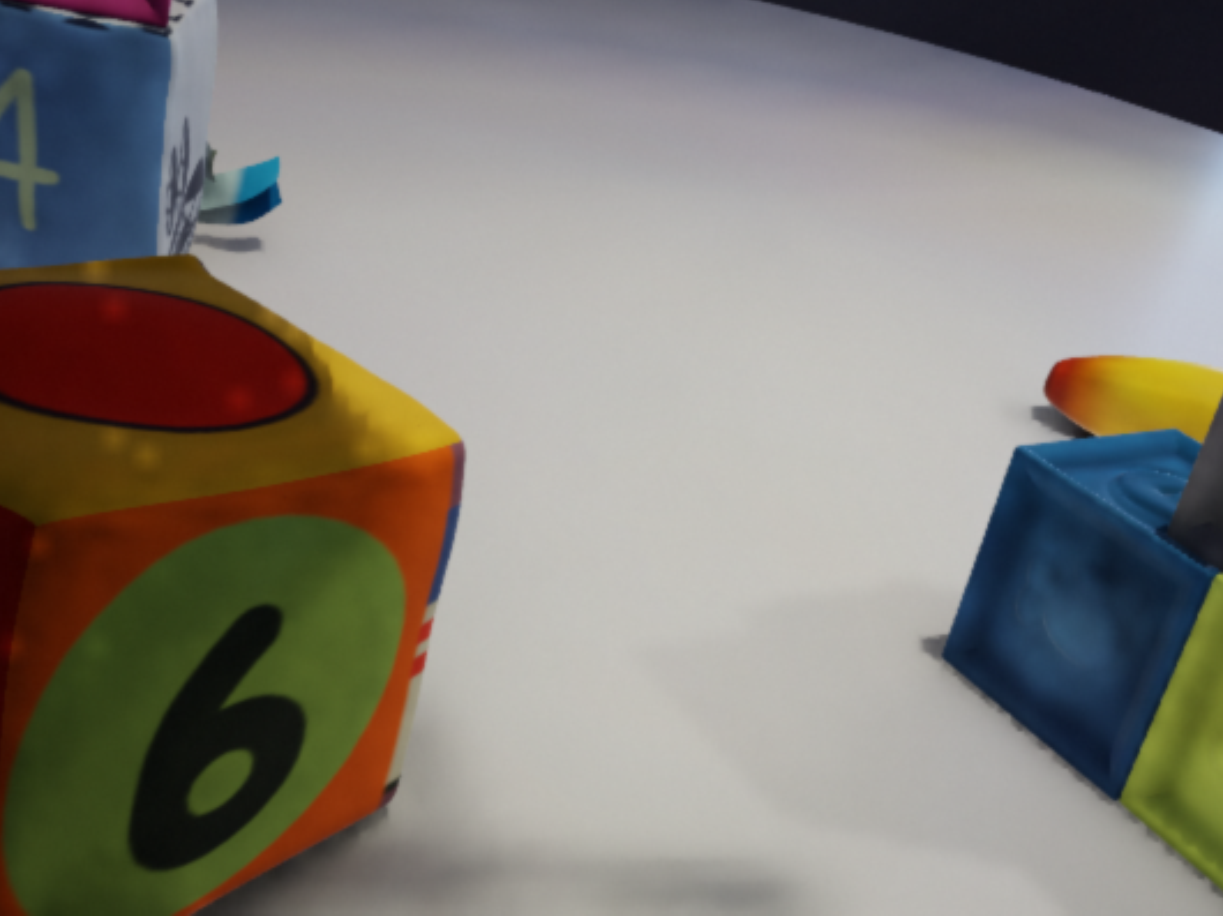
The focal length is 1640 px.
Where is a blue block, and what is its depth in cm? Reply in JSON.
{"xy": [1064, 661], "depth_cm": 34.4}
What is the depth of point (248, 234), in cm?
51.6
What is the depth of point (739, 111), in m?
0.816
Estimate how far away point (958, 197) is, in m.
0.756
